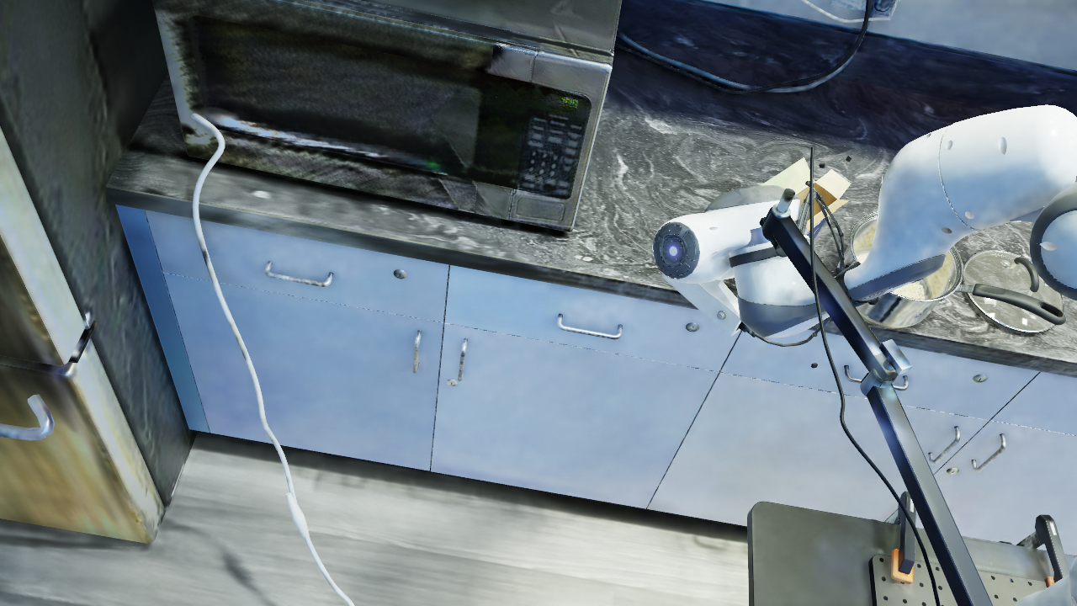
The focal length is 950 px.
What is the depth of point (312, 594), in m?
1.99
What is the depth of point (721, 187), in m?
1.63
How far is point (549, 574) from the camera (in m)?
2.09
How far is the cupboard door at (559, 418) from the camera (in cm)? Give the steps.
Physical size: about 48.2 cm
Edge pixels: (437, 397), (682, 440)
Size in pixels = sqrt((682 - 437)^2 + (440 - 397)^2) = 249 px
Depth = focal length * physical size / size in pixels = 950 * 48.2 / 249 = 183.9 cm
